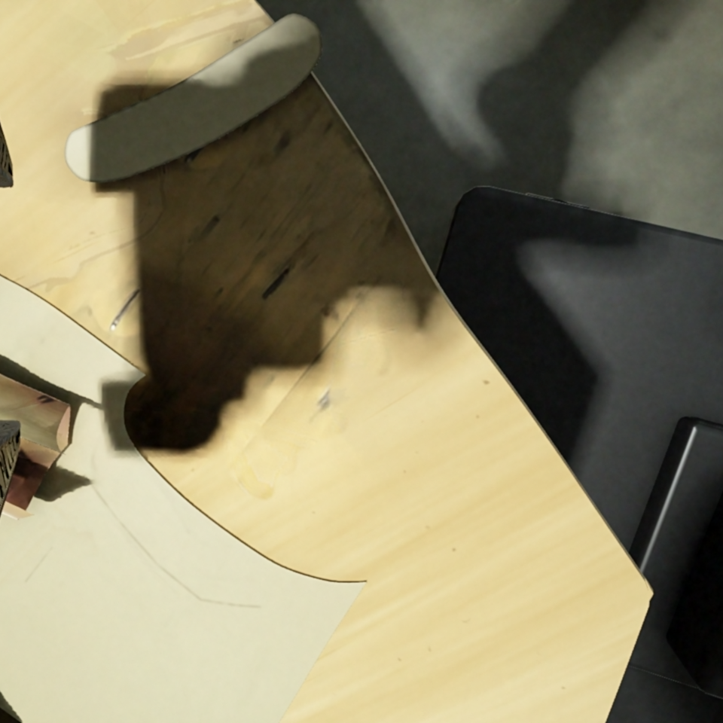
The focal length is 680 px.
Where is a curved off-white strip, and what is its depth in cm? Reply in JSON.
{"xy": [110, 140], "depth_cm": 22.8}
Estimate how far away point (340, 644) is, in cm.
23.8
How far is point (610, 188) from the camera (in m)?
0.905
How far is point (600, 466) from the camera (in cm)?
66.8
